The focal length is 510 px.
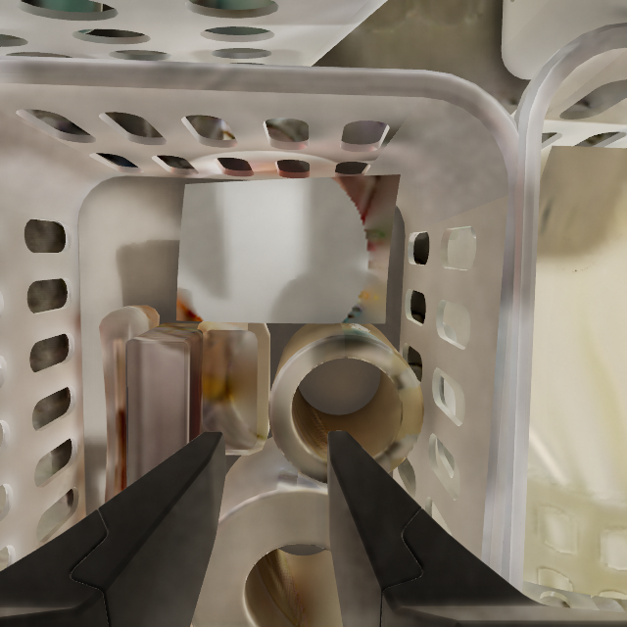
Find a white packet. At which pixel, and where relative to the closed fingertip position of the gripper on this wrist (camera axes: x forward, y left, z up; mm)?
(301, 240), offset (34, -5, 51)

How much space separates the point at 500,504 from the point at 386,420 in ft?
0.168

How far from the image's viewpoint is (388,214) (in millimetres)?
138

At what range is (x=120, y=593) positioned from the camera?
0.202ft

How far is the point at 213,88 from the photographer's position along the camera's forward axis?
87 millimetres

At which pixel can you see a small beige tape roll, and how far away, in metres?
[401,409], 0.130 metres

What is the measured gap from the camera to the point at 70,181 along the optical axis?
149 millimetres

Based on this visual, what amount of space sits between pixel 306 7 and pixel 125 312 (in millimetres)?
95

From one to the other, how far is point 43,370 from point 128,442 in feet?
0.117

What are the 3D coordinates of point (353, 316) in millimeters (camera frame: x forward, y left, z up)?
(149, -12, -1)

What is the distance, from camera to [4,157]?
12.0cm

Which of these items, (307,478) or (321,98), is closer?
(321,98)

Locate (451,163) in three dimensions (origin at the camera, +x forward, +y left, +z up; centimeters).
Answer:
(10.9, -2.9, 3.2)

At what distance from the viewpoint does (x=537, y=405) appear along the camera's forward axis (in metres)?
0.152

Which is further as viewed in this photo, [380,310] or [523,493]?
[380,310]

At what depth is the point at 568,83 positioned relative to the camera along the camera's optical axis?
0.324 feet

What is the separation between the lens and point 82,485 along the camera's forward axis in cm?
17.3

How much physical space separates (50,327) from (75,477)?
0.053m
